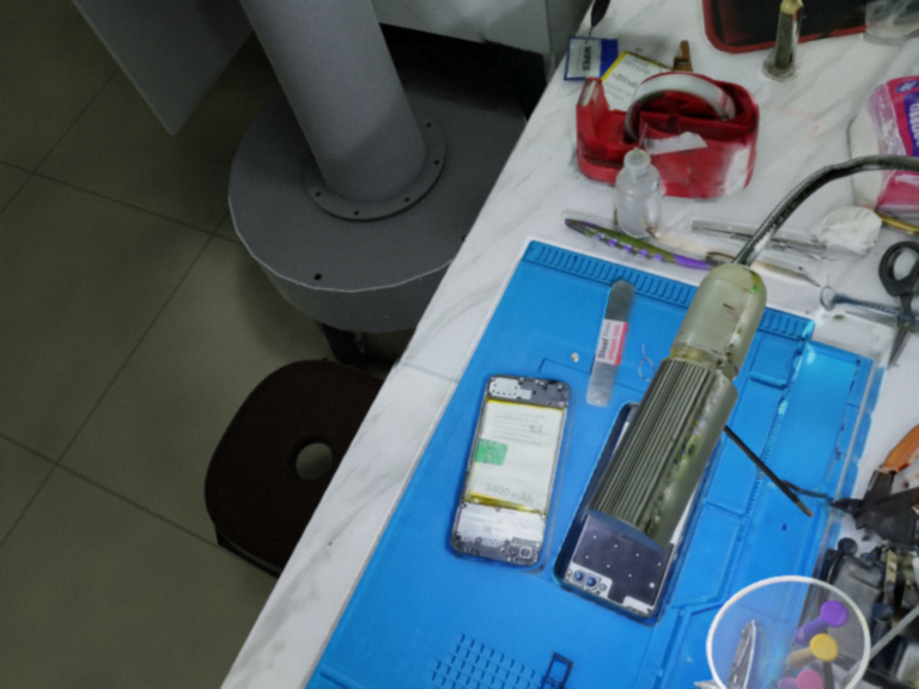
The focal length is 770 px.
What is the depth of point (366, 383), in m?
1.038
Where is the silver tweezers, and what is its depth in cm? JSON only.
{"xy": [787, 241], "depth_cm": 66.6}
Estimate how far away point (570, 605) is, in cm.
56.6
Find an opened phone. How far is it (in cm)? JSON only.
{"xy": [511, 441], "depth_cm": 62.2}
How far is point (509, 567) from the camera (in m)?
0.586
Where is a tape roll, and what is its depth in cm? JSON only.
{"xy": [663, 97], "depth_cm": 63.9}
